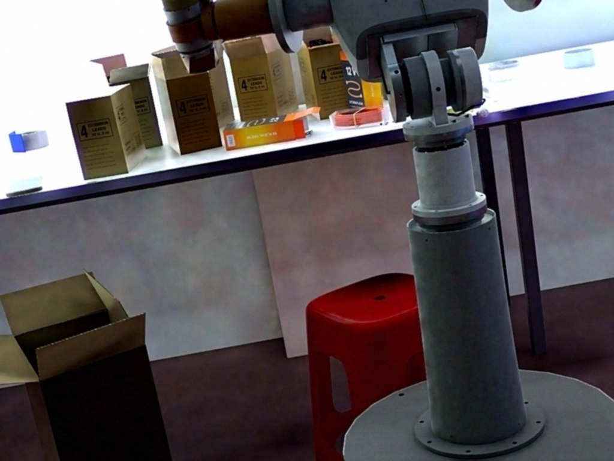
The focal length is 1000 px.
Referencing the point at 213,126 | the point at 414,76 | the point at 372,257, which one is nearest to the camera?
the point at 414,76

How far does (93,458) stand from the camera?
2.228 meters

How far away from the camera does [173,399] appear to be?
3.169 m

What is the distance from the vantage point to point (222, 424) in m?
2.931

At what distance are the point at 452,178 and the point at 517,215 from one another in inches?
48.59

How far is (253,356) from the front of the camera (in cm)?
340.2

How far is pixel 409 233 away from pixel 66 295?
1.107 meters

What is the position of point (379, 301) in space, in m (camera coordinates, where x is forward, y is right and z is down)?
(2.288, 0.167, 0.162)

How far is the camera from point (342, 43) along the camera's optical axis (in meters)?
1.847

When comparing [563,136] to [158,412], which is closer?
[158,412]

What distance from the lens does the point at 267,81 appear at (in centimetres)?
281.0

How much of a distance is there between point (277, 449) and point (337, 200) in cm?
86.3

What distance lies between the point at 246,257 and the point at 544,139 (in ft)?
3.619

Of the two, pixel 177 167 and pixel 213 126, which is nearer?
pixel 177 167

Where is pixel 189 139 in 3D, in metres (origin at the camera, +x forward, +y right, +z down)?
(2.583, -0.306, -0.236)

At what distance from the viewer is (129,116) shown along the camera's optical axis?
2.573 m

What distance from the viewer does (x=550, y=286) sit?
354.2 cm

